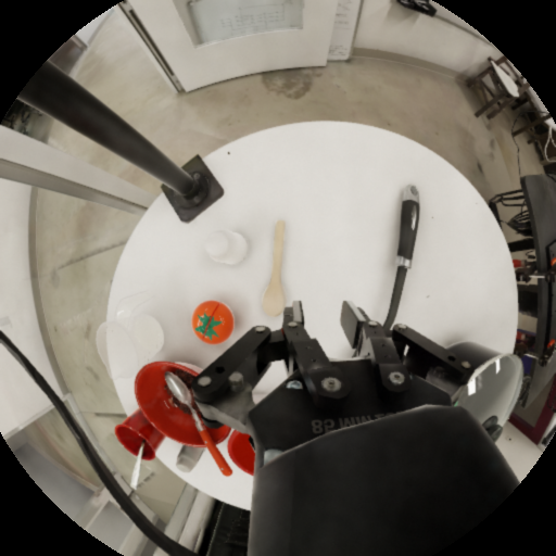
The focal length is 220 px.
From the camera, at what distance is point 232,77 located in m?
0.934

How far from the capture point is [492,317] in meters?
0.283

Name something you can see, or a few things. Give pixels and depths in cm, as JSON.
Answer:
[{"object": "red bowl", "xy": [154, 400], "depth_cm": 28.6}, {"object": "black utensil", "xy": [409, 206], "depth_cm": 25.7}, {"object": "red handled spoon", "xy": [171, 380], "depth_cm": 30.0}, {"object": "wooden spoon", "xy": [274, 306], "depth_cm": 29.4}, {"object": "clear measuring cup", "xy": [115, 346], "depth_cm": 25.9}, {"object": "tomato", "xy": [197, 324], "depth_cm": 25.7}]

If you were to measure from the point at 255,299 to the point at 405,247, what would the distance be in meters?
0.216

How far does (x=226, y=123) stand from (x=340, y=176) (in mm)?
1054

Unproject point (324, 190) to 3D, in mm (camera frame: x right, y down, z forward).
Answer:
(64, -121, 283)

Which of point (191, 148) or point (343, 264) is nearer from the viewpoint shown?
point (343, 264)

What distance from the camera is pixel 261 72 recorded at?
93.1cm

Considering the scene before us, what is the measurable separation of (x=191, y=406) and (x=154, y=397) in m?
0.070

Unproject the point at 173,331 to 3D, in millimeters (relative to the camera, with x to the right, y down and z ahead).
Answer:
(-162, 83, 305)

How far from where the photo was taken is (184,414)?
30.5 cm

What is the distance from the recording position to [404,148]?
0.271 metres

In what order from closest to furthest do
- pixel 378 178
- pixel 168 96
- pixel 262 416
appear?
pixel 262 416 → pixel 378 178 → pixel 168 96

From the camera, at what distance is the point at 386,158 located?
0.274 metres

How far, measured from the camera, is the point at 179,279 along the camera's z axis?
0.981 ft

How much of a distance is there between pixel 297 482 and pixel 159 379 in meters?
0.356

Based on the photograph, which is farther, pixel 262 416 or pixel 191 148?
pixel 191 148

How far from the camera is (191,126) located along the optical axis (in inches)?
38.45
